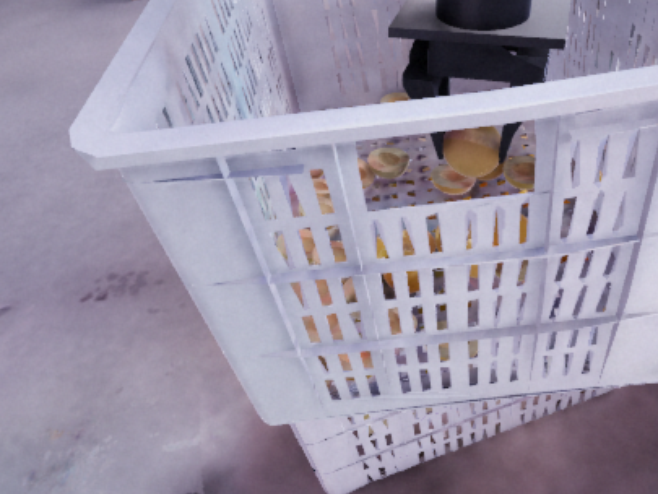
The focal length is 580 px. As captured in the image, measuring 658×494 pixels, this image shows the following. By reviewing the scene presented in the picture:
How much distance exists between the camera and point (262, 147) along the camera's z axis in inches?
10.85

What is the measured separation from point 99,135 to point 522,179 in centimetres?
43.9

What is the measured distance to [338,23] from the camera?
29.07 inches

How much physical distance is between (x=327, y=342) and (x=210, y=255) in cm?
10.6

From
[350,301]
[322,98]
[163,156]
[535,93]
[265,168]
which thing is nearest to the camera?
[535,93]

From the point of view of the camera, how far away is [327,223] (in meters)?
0.326

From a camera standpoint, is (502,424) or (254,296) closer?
(254,296)

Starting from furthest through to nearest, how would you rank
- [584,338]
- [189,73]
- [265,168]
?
[189,73]
[584,338]
[265,168]

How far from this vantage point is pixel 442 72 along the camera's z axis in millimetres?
358

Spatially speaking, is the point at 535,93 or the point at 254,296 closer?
the point at 535,93

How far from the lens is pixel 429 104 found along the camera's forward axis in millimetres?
269

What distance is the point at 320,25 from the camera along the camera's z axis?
74.1 centimetres

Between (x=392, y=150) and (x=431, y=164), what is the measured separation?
1.91 inches

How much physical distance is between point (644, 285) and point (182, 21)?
359 mm

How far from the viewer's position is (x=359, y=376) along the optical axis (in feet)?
1.411

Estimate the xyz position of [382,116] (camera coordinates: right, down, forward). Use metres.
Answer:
(0.025, -0.059, 0.269)

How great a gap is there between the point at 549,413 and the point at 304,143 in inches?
23.48

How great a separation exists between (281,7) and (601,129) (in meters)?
0.543

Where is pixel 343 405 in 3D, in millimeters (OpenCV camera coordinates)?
(12, 127, 458)

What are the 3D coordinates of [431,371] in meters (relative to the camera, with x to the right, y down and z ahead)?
(0.077, 0.093, 0.424)

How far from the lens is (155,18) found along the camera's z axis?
1.324 feet

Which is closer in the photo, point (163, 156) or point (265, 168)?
point (163, 156)

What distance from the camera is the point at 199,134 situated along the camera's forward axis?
285 millimetres
